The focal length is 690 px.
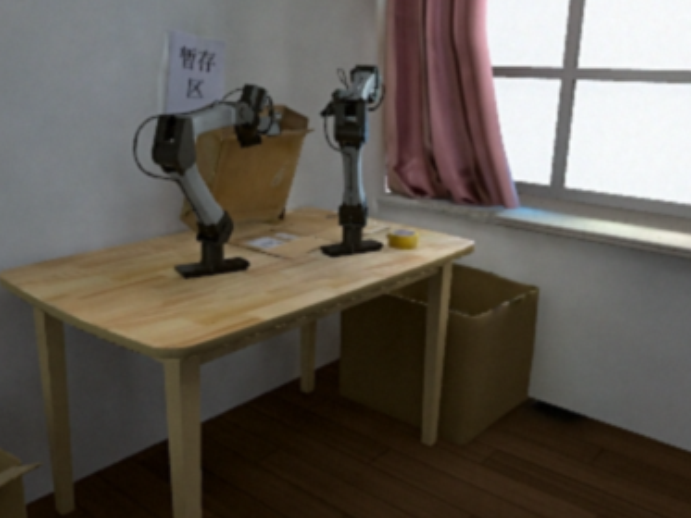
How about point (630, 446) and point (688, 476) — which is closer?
point (688, 476)

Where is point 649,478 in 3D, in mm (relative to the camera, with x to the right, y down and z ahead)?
(1015, 734, 2337)

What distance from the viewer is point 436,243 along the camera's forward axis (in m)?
2.283

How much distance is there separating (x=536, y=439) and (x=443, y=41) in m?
1.537

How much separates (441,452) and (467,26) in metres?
1.554

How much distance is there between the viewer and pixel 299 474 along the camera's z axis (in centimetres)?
228.7

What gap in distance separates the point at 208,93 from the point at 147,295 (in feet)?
2.845

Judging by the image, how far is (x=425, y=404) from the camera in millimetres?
2454

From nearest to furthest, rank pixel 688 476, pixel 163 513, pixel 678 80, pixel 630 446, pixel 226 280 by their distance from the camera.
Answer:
1. pixel 226 280
2. pixel 163 513
3. pixel 688 476
4. pixel 630 446
5. pixel 678 80

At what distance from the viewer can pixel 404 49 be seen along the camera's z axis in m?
2.855

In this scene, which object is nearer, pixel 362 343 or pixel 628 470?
pixel 628 470

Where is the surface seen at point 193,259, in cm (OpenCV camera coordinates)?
(-44.7, 0.2, 201.1)

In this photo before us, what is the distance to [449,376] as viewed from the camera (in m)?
2.465

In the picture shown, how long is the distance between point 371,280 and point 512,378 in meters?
1.080

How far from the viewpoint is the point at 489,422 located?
2.631 m

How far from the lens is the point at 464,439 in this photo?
2.494 m

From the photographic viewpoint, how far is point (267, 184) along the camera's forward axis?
2330 millimetres
